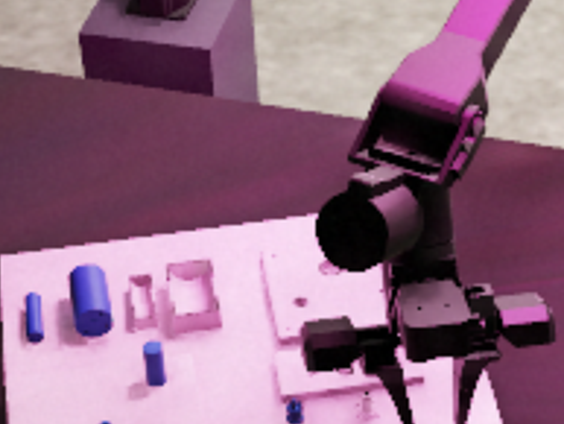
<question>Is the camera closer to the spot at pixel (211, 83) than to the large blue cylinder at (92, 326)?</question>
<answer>No</answer>
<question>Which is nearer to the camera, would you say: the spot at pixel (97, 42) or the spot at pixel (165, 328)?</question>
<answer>The spot at pixel (165, 328)</answer>
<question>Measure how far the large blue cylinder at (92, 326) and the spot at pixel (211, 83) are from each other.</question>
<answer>0.43 m</answer>
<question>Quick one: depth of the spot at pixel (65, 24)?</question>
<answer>3.38 m</answer>
